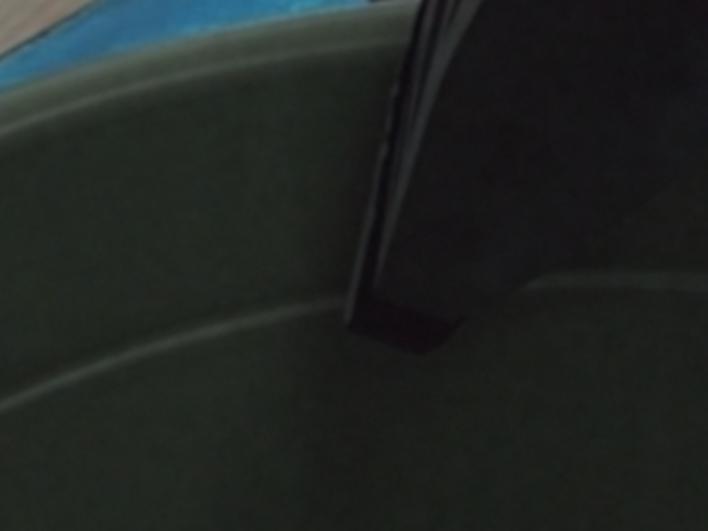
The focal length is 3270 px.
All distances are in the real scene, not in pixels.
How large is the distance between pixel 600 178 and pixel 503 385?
5.9 centimetres

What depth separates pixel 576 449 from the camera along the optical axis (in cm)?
34.6

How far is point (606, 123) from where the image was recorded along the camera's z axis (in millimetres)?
282

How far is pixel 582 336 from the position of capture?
33.8cm

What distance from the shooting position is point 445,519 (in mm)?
350

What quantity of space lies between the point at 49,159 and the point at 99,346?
0.023 metres

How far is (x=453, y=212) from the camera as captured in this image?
0.293 metres

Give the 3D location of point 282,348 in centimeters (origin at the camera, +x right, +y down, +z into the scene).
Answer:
(-0.7, 0.9, 33.5)

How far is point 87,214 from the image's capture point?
0.319 meters

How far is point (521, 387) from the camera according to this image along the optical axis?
1.121 ft

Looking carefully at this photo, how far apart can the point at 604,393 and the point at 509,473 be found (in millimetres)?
14

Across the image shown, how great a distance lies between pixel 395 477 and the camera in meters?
0.346

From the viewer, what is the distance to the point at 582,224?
0.957 feet

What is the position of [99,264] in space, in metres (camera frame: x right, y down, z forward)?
(-0.025, 0.000, 0.323)

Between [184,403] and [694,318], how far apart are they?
5.3 cm

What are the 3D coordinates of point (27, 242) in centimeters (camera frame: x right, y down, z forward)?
(-3.2, -0.2, 31.7)
